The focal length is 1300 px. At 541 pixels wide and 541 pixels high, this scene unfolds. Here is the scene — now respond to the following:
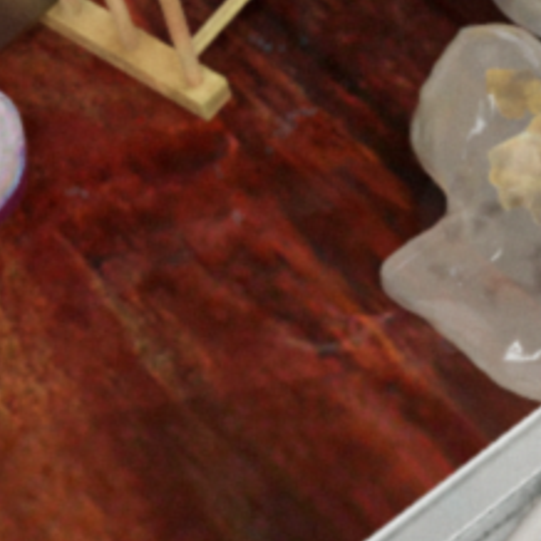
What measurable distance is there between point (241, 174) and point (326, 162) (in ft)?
0.143

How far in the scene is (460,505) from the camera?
57.0 cm

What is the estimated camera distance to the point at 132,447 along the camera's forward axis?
0.607 m

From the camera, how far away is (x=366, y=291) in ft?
2.051

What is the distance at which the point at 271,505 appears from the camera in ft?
1.914

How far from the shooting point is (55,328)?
0.643 meters

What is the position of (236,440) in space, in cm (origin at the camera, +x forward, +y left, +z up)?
(60.0, 1.5, -7.8)

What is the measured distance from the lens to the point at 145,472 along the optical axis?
60.0 cm

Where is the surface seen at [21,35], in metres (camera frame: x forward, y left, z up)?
(0.710, 0.134, 0.127)

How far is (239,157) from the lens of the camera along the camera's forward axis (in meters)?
0.673

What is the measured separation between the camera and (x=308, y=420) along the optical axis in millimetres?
599

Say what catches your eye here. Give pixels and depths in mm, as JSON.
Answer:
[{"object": "wooden rack", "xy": [189, 78], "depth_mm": 671}]

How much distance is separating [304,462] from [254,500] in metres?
0.028

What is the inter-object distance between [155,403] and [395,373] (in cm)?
11.3

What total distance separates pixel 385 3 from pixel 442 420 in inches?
9.61
